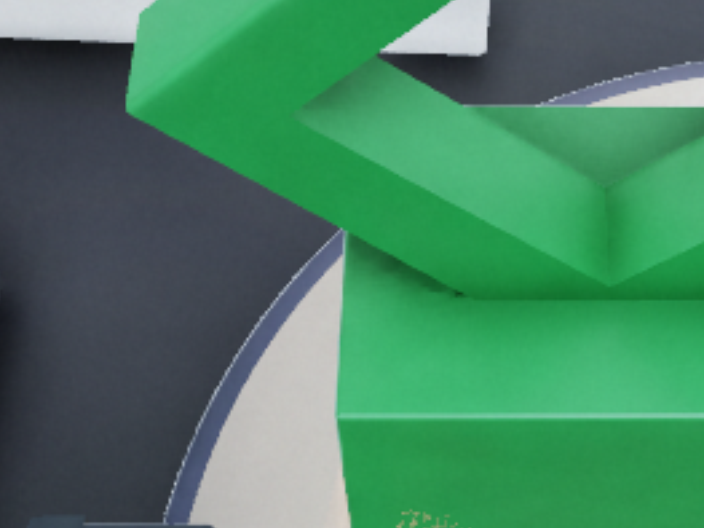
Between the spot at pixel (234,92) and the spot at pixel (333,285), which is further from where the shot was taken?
spot at pixel (333,285)
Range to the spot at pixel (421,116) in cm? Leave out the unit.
6.6
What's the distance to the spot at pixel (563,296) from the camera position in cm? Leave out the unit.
7.0
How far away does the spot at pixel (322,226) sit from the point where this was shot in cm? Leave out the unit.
36.2
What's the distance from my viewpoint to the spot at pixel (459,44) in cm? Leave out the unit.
38.1
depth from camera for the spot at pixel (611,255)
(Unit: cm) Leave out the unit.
7.0
